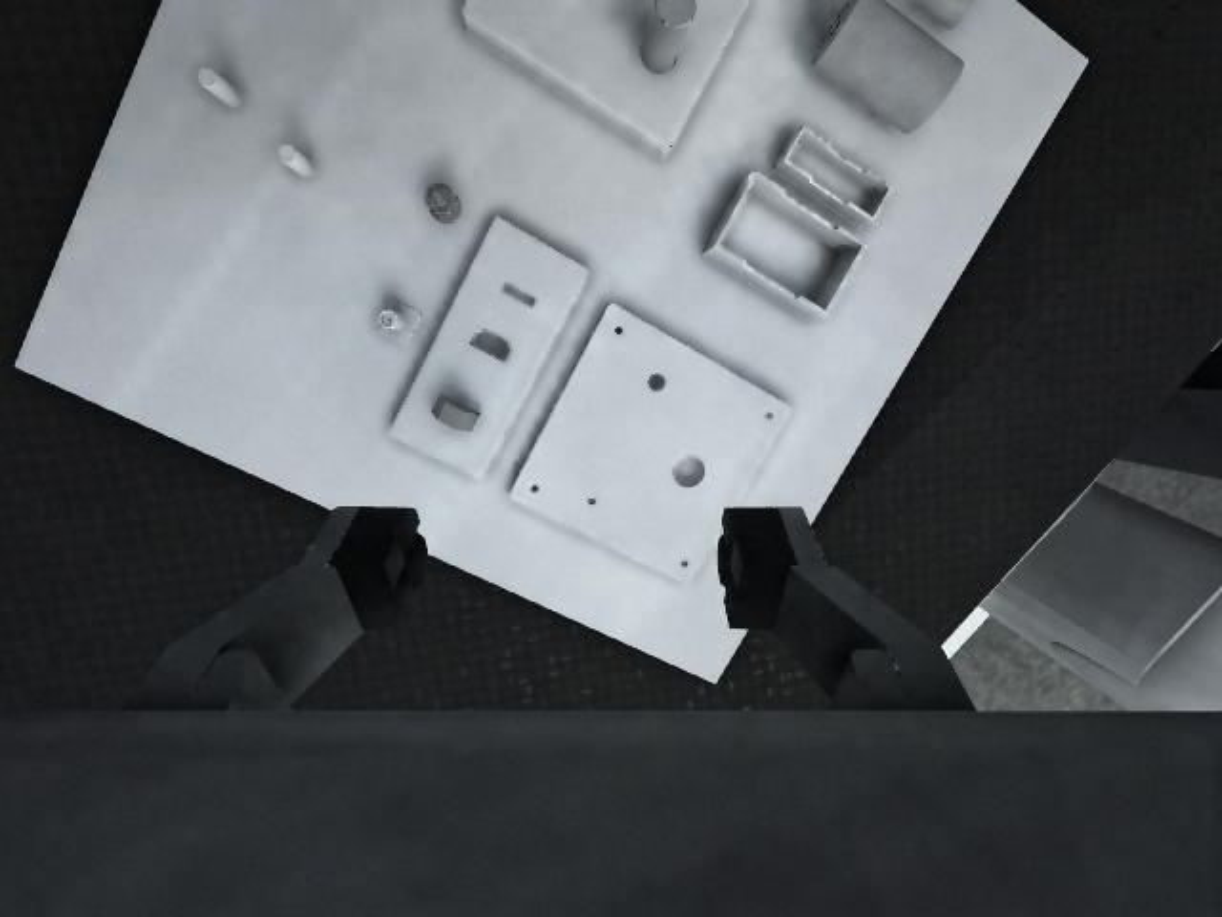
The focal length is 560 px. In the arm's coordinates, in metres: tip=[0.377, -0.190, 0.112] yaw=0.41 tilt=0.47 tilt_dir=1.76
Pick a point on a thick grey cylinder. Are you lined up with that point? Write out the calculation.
Thick grey cylinder: at (907, 75)
Where the gripper would land: (556, 423)
Offset right in the picture ≈ 0.157 m
Offset up in the picture ≈ 0.154 m
Picture right, in the arm's axes = (cos(yaw), sin(yaw)) = (cos(0.41), sin(0.41)) = (0.917, 0.399)
Picture up, in the arm's axes = (-sin(yaw), cos(yaw)) = (-0.399, 0.917)
Move = offset right × picture right + offset up × picture up = 0.157 × (0.917, 0.399) + 0.154 × (-0.399, 0.917) = (0.083, 0.204) m
New position = tip + move = (0.377, -0.190) + (0.083, 0.204) = (0.460, 0.014) m
Distance to move = √(0.083² + 0.204²) = 0.220 m
Lined up (within 0.02 m)? 0.220 ≥ 0.02, so no
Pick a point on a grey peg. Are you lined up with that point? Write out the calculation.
Grey peg: at (659, 31)
Where the gripper would land: (556, 423)
Offset right in the picture ≈ 0.043 m
Offset up in the picture ≈ 0.160 m
Picture right, in the arm's axes = (cos(yaw), sin(yaw)) = (cos(0.41), sin(0.41)) = (0.917, 0.399)
Picture up, in the arm's axes = (-sin(yaw), cos(yaw)) = (-0.399, 0.917)
Move = offset right × picture right + offset up × picture up = 0.043 × (0.917, 0.399) + 0.160 × (-0.399, 0.917) = (-0.024, 0.164) m
New position = tip + move = (0.377, -0.190) + (-0.024, 0.164) = (0.353, -0.026) m
Distance to move = √((-0.024)² + 0.164²) = 0.166 m
Lined up (within 0.02 m)? 0.166 ≥ 0.02, so no
